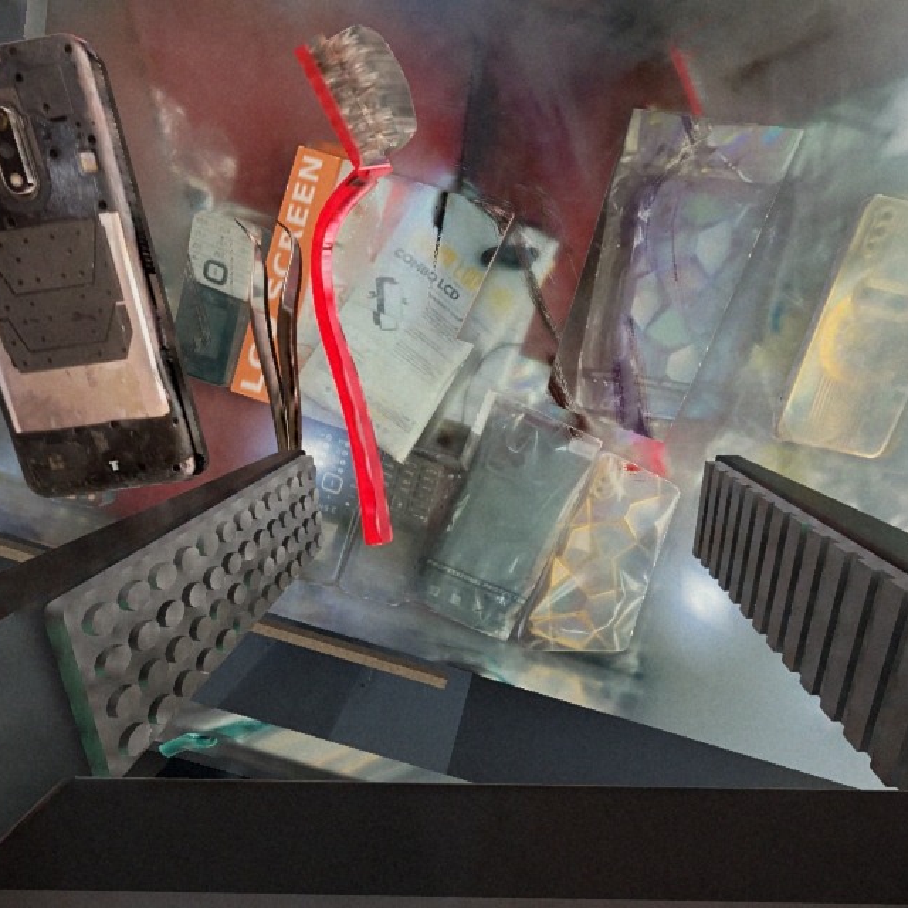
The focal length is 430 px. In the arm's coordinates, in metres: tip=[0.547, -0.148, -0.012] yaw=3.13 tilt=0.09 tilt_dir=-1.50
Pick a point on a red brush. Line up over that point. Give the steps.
Red brush: at (363, 84)
Going straight down, the gripper lands at: (510, 443)
Offset right in the image ≈ -0.050 m
Offset up in the image ≈ 0.121 m
Image right, in the arm's axes = (cos(yaw), sin(yaw)) = (cos(3.13), sin(3.13)) = (-1.000, 0.012)
Image up, in the arm's axes = (-sin(yaw), cos(yaw)) = (-0.012, -1.000)
Move = offset right * image right + offset up * image up = -0.050 * (-1.000, 0.012) + 0.121 * (-0.012, -1.000) = (0.049, -0.122) m
Goal = tip + move = (0.547, -0.148) + (0.049, -0.122) = (0.596, -0.270) m
Length of the move = sqrt(0.049^2 + (-0.122)^2) = 0.131 m
Lined up already (within 0.02 m)? 0.131 >= 0.02, so no
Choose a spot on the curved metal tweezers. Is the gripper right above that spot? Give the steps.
Curved metal tweezers: at (288, 405)
Going straight down, the gripper lands at: (510, 443)
Offset right in the image ≈ -0.086 m
Offset up in the image ≈ 0.015 m
Image right, in the arm's axes = (cos(yaw), sin(yaw)) = (cos(3.13), sin(3.13)) = (-1.000, 0.012)
Image up, in the arm's axes = (-sin(yaw), cos(yaw)) = (-0.012, -1.000)
Move = offset right * image right + offset up * image up = -0.086 * (-1.000, 0.012) + 0.015 * (-0.012, -1.000) = (0.086, -0.016) m
Goal = tip + move = (0.547, -0.148) + (0.086, -0.016) = (0.633, -0.164) m
Length of the move = sqrt(0.086^2 + (-0.016)^2) = 0.087 m
Lined up (within 0.02 m)? 0.087 >= 0.02, so no
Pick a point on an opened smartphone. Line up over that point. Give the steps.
Opened smartphone: at (46, 195)
Going straight down, the gripper lands at: (510, 443)
Offset right in the image ≈ -0.166 m
Offset up in the image ≈ 0.088 m
Image right, in the arm's axes = (cos(yaw), sin(yaw)) = (cos(3.13), sin(3.13)) = (-1.000, 0.012)
Image up, in the arm's axes = (-sin(yaw), cos(yaw)) = (-0.012, -1.000)
Move = offset right * image right + offset up * image up = -0.166 * (-1.000, 0.012) + 0.088 * (-0.012, -1.000) = (0.165, -0.090) m
Goal = tip + move = (0.547, -0.148) + (0.165, -0.090) = (0.712, -0.238) m
Length of the move = sqrt(0.165^2 + (-0.090)^2) = 0.188 m
Lined up already (within 0.02 m)? 0.188 >= 0.02, so no
